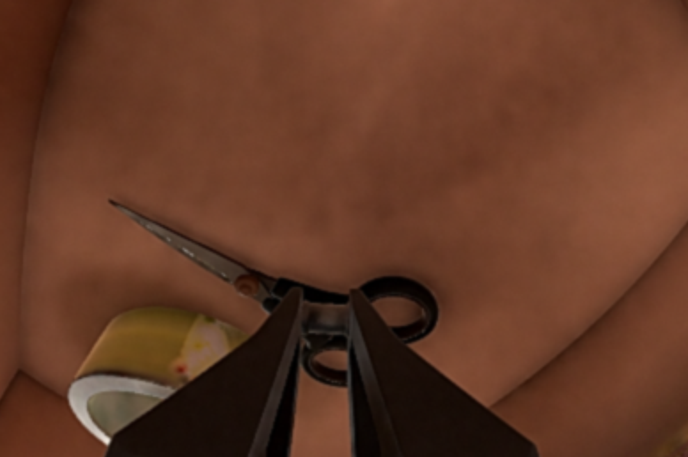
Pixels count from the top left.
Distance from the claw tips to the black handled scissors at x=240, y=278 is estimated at 3.8 cm.
